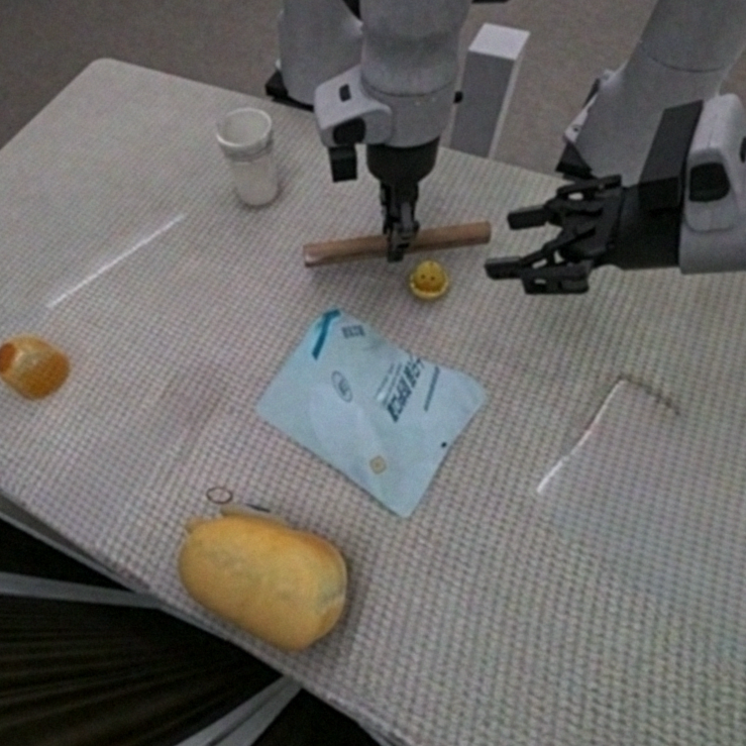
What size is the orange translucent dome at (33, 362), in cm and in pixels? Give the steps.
True size: about 7.2 cm
Opposite edges: (9, 387), (51, 345)
Apparent size = sqrt((51 - 9)^2 + (387 - 345)^2) = 59 px
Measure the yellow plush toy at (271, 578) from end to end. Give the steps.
True size: about 16.7 cm
Opposite edges: (186, 531), (339, 615)
Apparent size = sqrt((339 - 186)^2 + (615 - 531)^2) = 175 px
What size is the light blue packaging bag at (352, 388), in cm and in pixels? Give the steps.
True size: about 22.7 cm
Opposite edges: (296, 348), (445, 454)
Apparent size = sqrt((445 - 296)^2 + (454 - 348)^2) = 183 px
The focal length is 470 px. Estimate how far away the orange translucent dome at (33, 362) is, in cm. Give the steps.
Distance = focal length * true size / apparent size = 470 * 7.2 / 59 = 57.4 cm
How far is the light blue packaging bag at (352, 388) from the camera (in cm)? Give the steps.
Distance = focal length * true size / apparent size = 470 * 22.7 / 183 = 58.3 cm
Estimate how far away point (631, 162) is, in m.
0.64
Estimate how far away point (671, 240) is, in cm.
38.8
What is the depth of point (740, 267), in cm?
37.6
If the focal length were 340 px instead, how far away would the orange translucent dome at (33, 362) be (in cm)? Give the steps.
Distance = focal length * true size / apparent size = 340 * 7.2 / 59 = 41.5 cm
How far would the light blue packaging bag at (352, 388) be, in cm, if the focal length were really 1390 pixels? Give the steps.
Distance = focal length * true size / apparent size = 1390 * 22.7 / 183 = 172.4 cm
